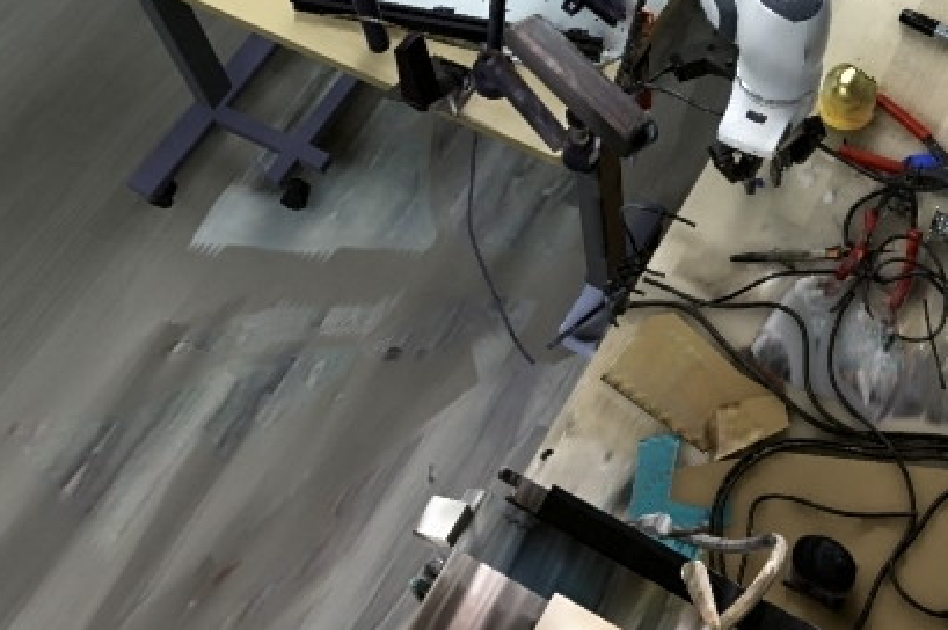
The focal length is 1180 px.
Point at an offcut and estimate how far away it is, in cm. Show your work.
Position in the image: (664, 390)
Edges: (658, 419), (715, 350)
Span in the image = sqrt((715 - 658)**2 + (419 - 350)**2) = 89 px
True span ~ 10.4 cm
Depth = focal length * true span / span in the image = 1180 * 10.4 / 89 = 137.9 cm
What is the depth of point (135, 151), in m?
2.657
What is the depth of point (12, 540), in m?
2.221
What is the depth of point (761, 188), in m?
1.432
